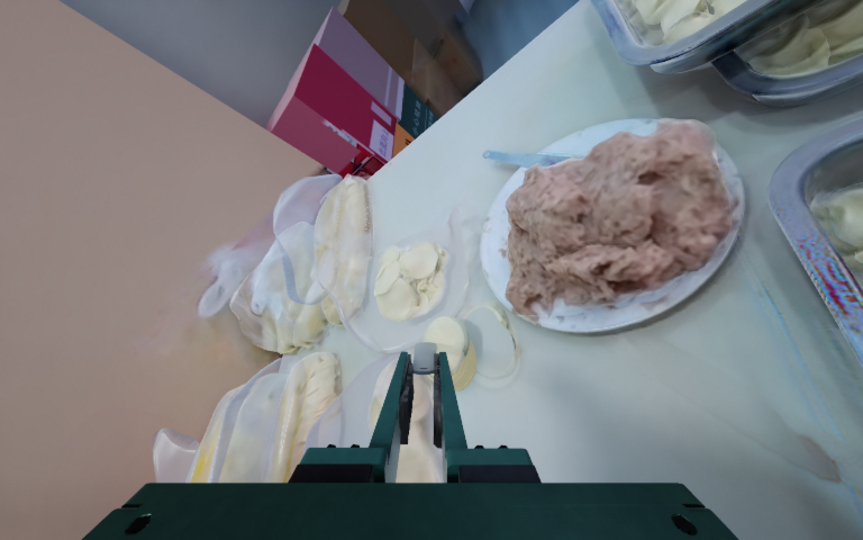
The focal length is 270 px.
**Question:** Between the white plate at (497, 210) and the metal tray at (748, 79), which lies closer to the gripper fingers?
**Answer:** The white plate.

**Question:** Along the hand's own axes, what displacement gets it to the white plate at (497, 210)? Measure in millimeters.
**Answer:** 92 mm right / 98 mm up / 218 mm forward.

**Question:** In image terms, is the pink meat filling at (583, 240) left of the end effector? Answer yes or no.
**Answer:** No.

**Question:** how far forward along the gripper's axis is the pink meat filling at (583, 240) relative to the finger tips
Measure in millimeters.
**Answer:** 84 mm.

